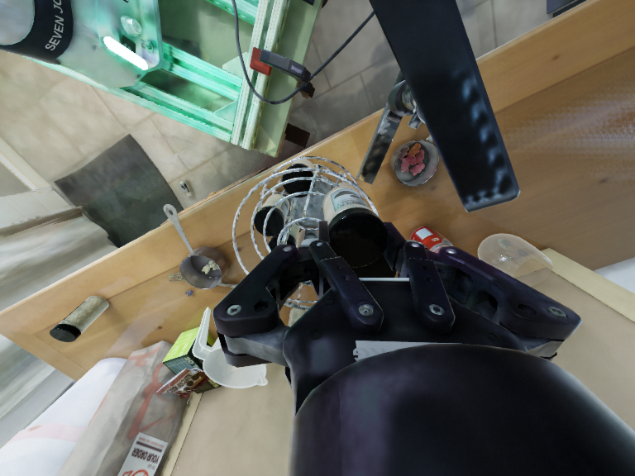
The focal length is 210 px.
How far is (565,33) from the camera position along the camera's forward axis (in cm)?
30.2

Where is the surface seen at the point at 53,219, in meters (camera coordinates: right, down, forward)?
(-1.367, -0.096, 1.101)

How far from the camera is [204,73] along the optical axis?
0.384 meters

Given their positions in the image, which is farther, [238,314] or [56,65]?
[56,65]

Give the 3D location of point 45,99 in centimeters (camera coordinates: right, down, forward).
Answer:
(-139.0, -70.6, 108.5)

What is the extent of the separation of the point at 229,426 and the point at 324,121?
1.244 metres

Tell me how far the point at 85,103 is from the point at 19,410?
1.368 metres

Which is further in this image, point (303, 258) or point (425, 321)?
point (303, 258)

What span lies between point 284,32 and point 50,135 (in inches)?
63.28

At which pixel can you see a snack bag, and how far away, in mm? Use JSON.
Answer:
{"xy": [196, 380], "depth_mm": 475}

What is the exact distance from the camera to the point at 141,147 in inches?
46.45

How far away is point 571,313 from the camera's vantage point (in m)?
0.080

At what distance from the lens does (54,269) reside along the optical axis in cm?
105.3

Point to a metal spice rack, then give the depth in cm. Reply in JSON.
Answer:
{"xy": [309, 204], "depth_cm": 39.9}

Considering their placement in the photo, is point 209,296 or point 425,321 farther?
point 209,296

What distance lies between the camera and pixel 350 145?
1.198 ft

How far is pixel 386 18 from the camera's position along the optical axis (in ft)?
0.396

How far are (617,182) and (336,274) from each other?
633mm

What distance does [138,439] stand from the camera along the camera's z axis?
424 millimetres

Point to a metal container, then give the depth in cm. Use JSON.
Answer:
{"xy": [192, 264], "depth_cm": 46.6}
